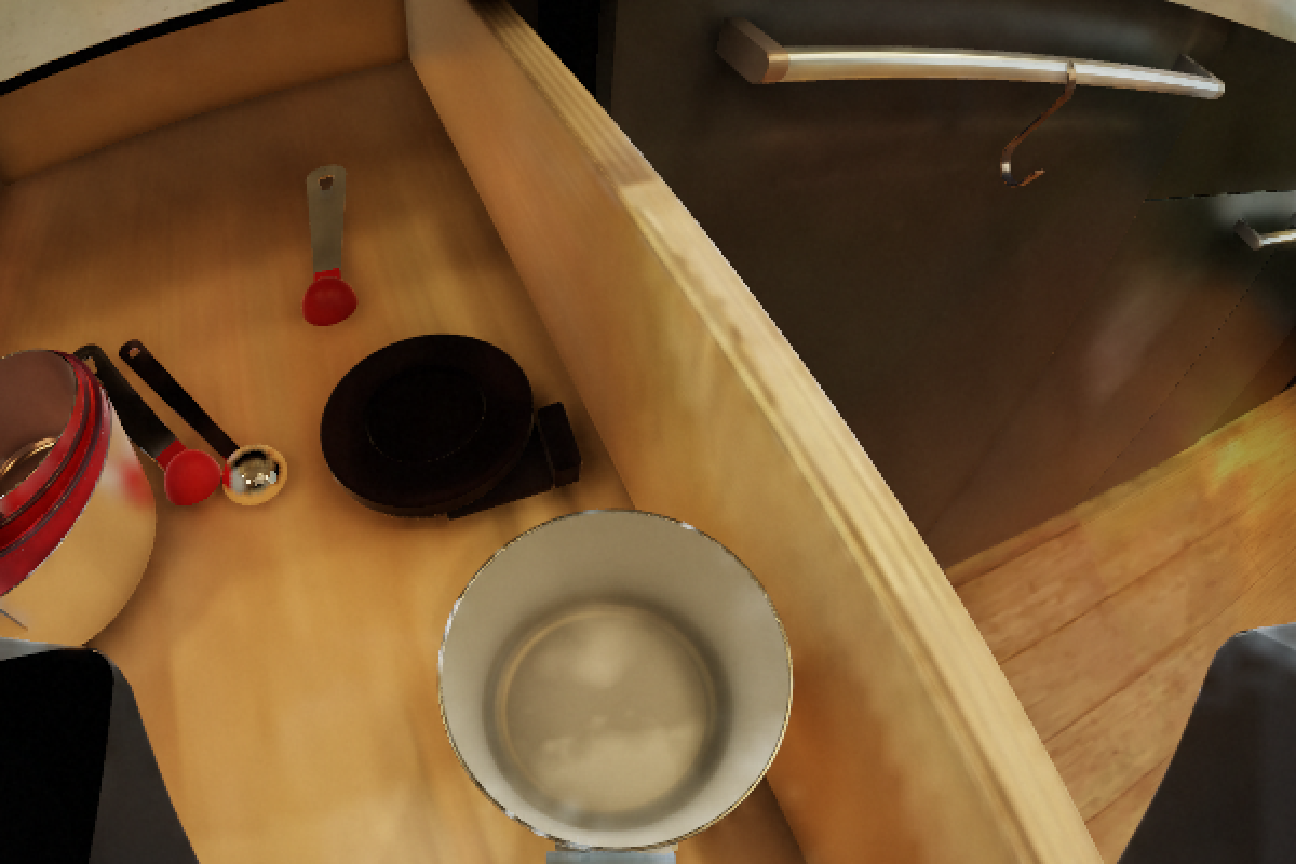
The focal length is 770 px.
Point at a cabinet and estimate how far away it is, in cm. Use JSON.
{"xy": [1033, 454], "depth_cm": 74.4}
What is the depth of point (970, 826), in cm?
9.6
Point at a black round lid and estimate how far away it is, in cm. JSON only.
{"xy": [389, 422], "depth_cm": 21.7}
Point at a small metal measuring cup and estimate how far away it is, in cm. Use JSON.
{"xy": [631, 748], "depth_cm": 13.7}
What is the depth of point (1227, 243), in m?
0.53
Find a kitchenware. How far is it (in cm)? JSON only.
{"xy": [115, 528], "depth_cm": 17.3}
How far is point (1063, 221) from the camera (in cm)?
40.7
